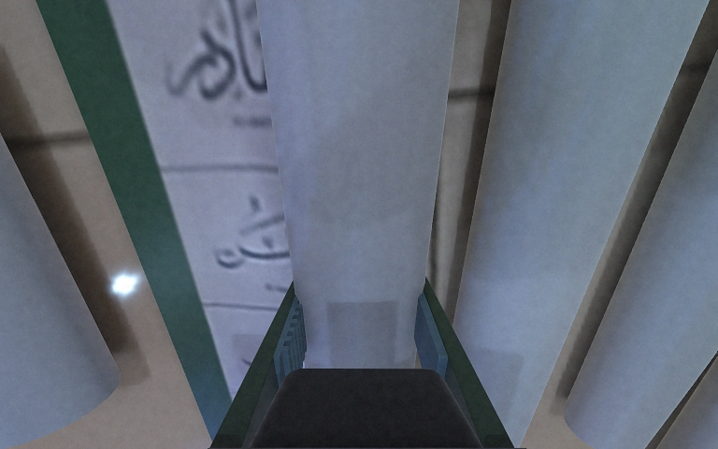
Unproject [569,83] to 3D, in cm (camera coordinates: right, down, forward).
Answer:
(6.8, -4.6, 8.2)

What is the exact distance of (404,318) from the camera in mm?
103

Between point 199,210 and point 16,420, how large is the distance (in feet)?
0.392

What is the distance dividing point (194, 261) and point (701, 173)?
0.254 meters

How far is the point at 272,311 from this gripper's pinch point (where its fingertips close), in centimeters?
5.4

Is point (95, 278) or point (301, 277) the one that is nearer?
point (301, 277)

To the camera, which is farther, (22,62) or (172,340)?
(172,340)

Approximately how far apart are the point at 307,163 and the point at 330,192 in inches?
0.43

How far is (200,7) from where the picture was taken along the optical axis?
9.0 centimetres

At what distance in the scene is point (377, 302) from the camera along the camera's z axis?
0.094 metres

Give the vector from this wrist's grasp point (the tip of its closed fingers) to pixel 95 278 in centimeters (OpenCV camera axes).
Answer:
(-14.2, -0.5, 1.1)

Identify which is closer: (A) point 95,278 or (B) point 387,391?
(B) point 387,391

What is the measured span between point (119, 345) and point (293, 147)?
0.584 feet

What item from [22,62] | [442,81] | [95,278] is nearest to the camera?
[442,81]

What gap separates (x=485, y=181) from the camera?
0.113 metres

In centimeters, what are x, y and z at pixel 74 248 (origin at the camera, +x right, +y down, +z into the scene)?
(-14.5, 1.2, 12.9)

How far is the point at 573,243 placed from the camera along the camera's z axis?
10.0cm

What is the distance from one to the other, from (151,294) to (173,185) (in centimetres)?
7.0

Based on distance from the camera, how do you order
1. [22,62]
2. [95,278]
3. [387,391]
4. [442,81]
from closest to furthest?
[387,391], [442,81], [22,62], [95,278]

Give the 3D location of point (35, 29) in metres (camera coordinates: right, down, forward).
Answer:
(-0.122, -0.074, 0.096)

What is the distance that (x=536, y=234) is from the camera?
0.101 metres

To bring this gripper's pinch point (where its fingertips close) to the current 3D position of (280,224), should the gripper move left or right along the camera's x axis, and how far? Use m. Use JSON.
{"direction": "left", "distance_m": 0.037}

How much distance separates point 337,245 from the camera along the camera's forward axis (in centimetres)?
8.4

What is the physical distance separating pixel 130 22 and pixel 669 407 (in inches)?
13.83

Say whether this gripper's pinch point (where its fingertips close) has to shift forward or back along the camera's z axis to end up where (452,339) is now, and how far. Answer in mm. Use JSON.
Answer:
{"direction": "back", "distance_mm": 41}

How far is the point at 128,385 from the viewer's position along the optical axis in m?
0.167

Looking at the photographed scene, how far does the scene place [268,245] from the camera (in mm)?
126
